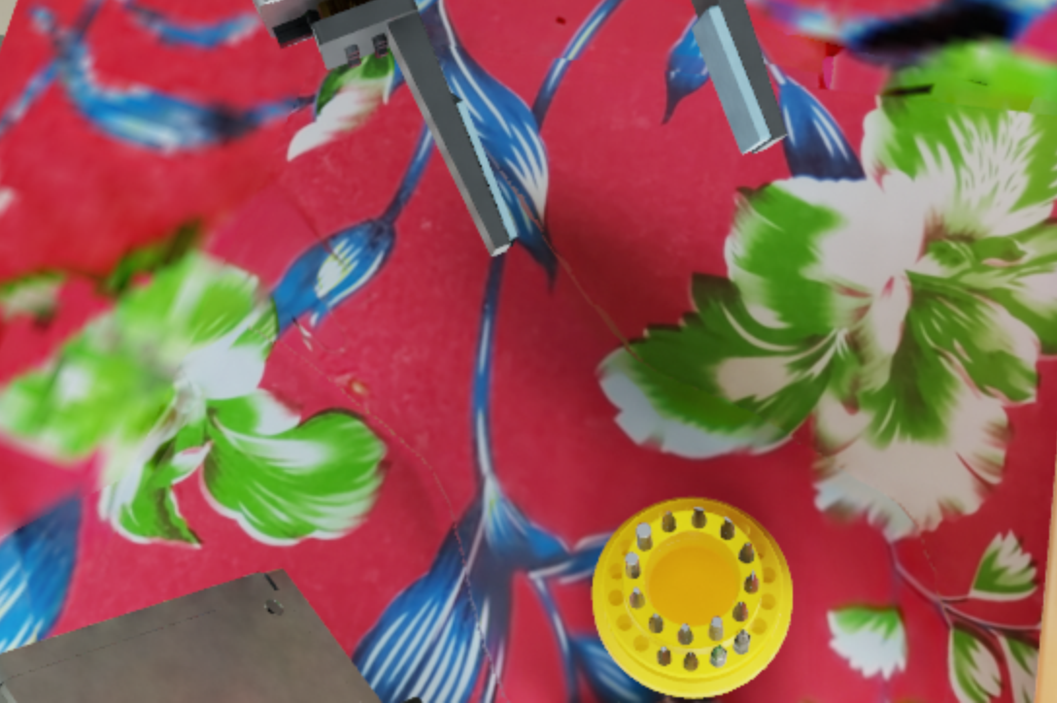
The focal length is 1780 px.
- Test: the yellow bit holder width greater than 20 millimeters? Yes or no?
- Yes
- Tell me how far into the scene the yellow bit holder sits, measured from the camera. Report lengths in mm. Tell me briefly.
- 492 millimeters or so.
